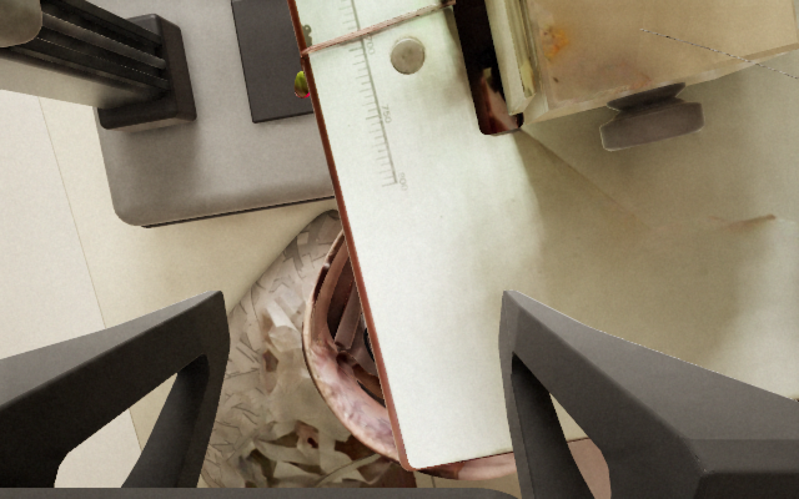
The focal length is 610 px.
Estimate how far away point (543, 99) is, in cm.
34.1
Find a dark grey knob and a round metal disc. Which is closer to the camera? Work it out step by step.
Dark grey knob: at (661, 105), depth ~ 36.9 cm
Round metal disc: at (413, 56), depth ~ 44.0 cm
Depths: 36.9 < 44.0
Closer: dark grey knob
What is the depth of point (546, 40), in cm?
32.6
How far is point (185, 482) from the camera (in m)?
0.107
